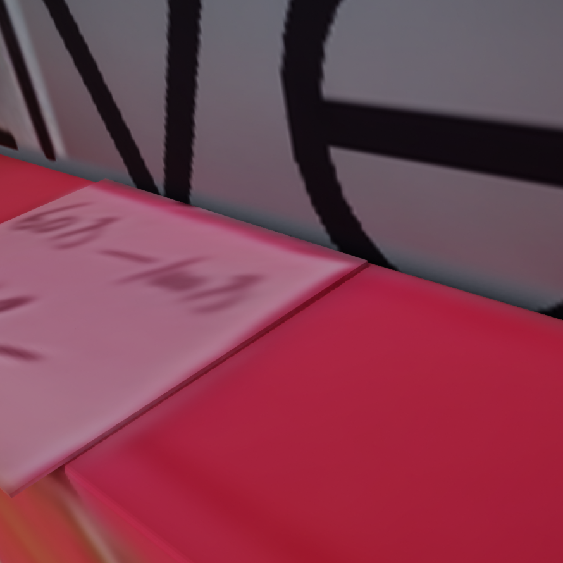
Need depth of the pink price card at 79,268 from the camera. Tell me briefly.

Estimated at 20.8 centimeters.

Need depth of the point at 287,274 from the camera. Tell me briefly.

Estimated at 18.7 centimeters.

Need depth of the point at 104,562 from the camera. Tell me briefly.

Estimated at 15.0 centimeters.

